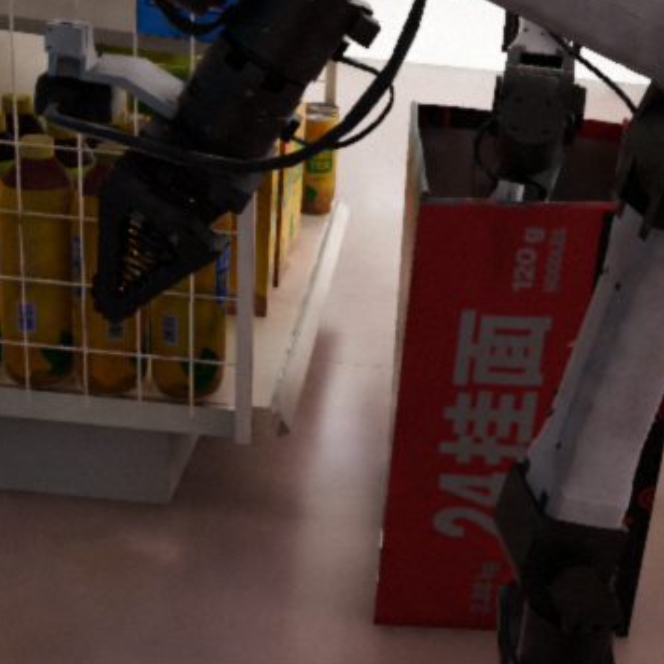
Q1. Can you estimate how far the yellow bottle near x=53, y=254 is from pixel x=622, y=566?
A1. 599 mm

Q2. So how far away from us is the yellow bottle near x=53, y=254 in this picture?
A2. 1128 mm

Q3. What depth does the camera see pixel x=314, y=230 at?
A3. 1669 mm

